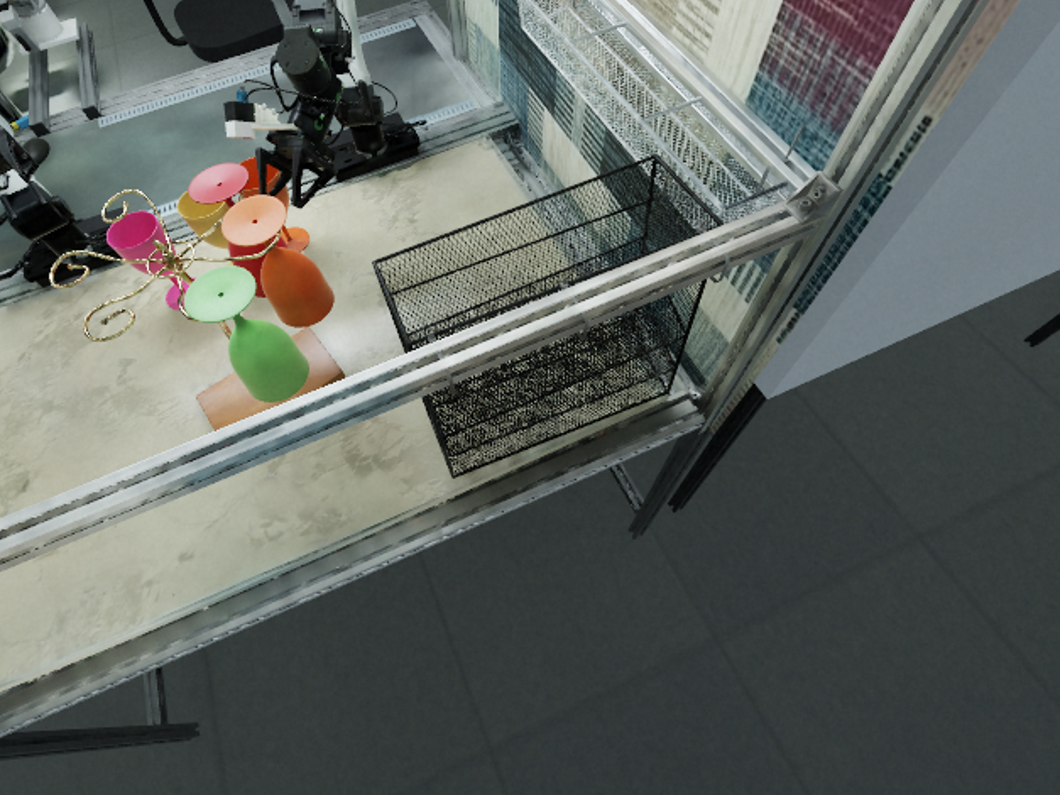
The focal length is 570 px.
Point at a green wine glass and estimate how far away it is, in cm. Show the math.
Position in the image: (273, 371)
Edges: (204, 274), (296, 392)
Span in pixels = sqrt((296 - 204)**2 + (392 - 274)**2) = 150 px
Physical span ~ 17.8 cm
Depth = focal length * physical span / span in pixels = 570 * 17.8 / 150 = 67.6 cm
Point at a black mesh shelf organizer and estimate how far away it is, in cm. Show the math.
Position in the image: (453, 474)
Edges: (433, 429), (691, 327)
Span in pixels = sqrt((691 - 433)**2 + (429 - 327)**2) = 277 px
Physical span ~ 32.7 cm
Depth = focal length * physical span / span in pixels = 570 * 32.7 / 277 = 67.3 cm
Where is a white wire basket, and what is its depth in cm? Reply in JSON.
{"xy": [577, 82], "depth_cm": 70.6}
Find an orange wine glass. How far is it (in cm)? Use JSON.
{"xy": [293, 291], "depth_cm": 71.5}
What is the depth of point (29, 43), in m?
1.304
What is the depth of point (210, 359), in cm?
97.3
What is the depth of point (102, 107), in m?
1.393
